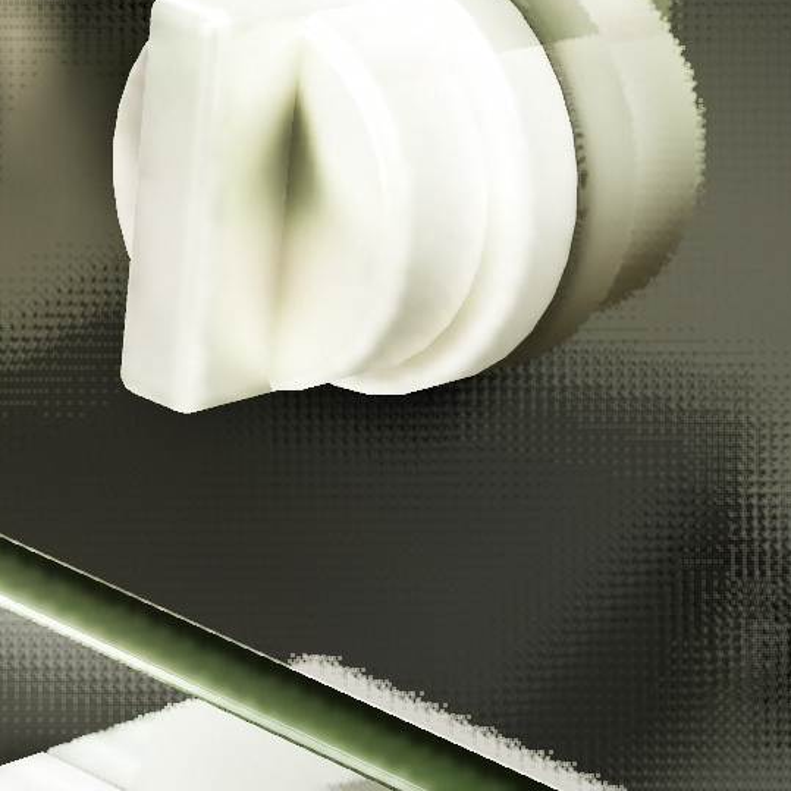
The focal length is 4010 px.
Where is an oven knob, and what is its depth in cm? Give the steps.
Location: (420, 135)
Edges: (114, 188), (573, 150)
Size in pixels = √((573 - 114)² + (188 - 150)²) = 461 px
True size ≈ 4.6 cm
Distance = focal length × true size / size in pixels = 4010 × 4.6 / 461 = 40.0 cm
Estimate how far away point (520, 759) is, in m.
0.402
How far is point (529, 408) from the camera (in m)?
0.395
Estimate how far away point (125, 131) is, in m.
0.391
